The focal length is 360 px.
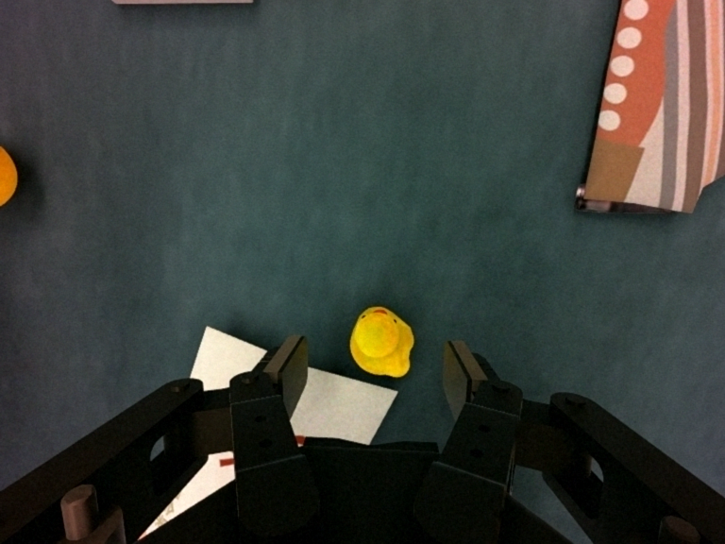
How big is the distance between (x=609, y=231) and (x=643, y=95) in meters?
0.067

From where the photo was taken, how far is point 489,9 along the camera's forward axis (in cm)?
17.9

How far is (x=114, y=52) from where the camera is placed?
0.630ft

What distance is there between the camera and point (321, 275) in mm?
208

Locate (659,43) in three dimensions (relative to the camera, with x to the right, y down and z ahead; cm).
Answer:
(13.5, -10.4, 16.2)

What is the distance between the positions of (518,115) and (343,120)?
92 mm

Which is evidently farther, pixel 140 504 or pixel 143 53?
pixel 143 53

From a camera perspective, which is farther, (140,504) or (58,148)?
(58,148)

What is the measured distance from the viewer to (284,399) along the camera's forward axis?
118 millimetres

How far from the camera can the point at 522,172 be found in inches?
7.55

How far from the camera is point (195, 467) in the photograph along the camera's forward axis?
102 mm

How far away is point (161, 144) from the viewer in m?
0.199

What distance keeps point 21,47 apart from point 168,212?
0.115 meters

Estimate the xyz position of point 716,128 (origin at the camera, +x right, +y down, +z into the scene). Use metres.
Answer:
(0.161, -0.065, 0.163)

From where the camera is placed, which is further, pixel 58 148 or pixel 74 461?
pixel 58 148

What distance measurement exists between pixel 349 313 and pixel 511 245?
0.326ft

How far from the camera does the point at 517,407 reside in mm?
95
